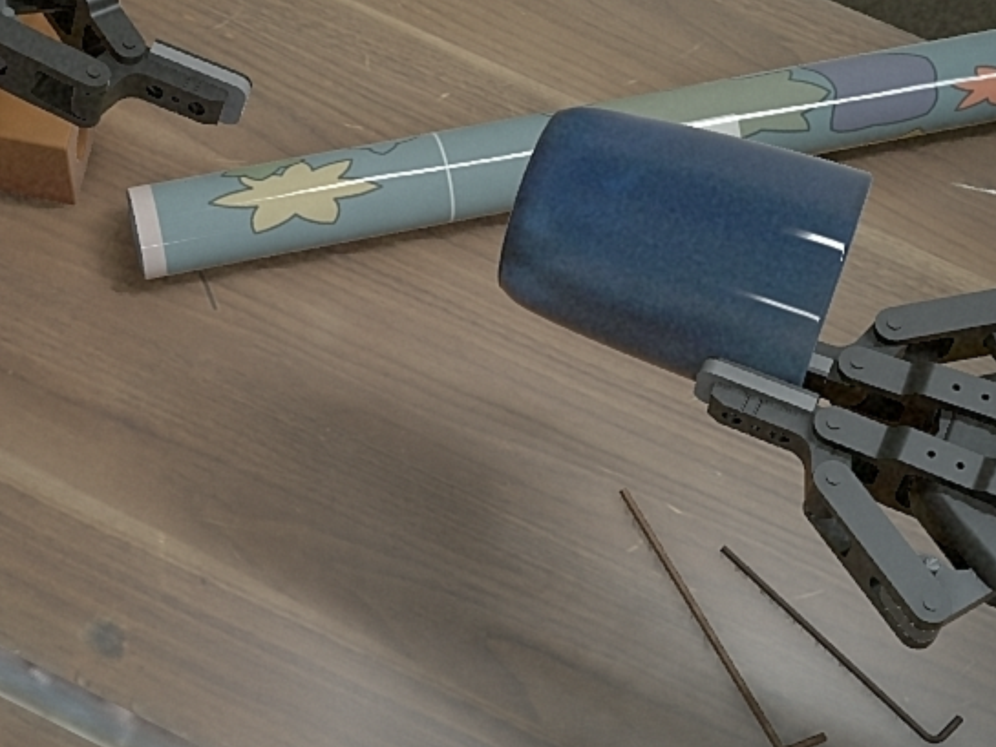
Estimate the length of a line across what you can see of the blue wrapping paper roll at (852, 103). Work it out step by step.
Real size ≈ 4.1 cm
Edge pixels: (844, 56), (860, 145)
Size in pixels = sqrt((860 - 844)^2 + (145 - 56)^2) = 90 px
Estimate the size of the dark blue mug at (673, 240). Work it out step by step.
Real size ≈ 10.4 cm
Edge pixels: (519, 189), (833, 294)
Size in pixels = sqrt((833 - 519)^2 + (294 - 189)^2) = 331 px
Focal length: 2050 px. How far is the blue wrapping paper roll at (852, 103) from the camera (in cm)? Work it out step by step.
Depth = focal length * real size / size in pixels = 2050 * 4.1 / 90 = 93.4 cm
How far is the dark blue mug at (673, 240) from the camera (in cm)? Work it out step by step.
Depth = focal length * real size / size in pixels = 2050 * 10.4 / 331 = 64.4 cm
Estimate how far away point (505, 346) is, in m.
0.908
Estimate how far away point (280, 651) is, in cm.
84.9
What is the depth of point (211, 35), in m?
0.983
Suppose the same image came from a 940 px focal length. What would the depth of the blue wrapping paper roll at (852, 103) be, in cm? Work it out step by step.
Depth = focal length * real size / size in pixels = 940 * 4.1 / 90 = 42.8 cm
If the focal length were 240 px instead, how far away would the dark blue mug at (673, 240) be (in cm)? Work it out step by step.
Depth = focal length * real size / size in pixels = 240 * 10.4 / 331 = 7.5 cm
